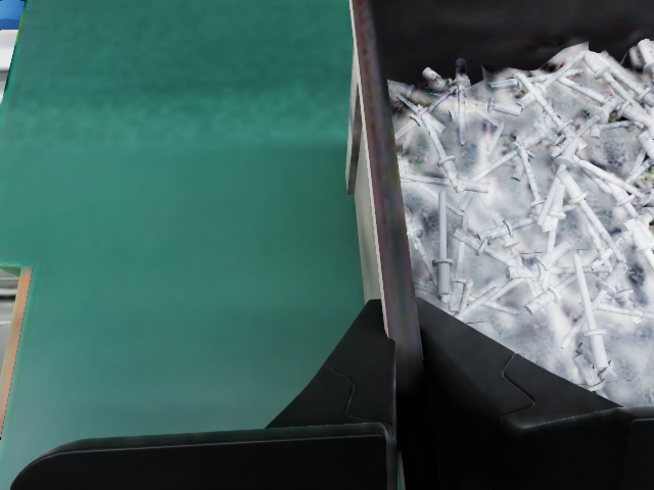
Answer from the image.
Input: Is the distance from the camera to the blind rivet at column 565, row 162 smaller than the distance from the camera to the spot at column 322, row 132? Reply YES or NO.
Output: YES
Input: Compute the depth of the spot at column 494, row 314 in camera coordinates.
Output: Close to 12.7 cm.
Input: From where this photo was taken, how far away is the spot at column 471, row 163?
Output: It's about 13.7 cm away.
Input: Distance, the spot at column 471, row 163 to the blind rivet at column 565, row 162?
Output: Just about 2.3 cm.
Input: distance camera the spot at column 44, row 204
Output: 24.8 cm from the camera.
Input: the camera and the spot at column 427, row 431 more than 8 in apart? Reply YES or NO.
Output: NO
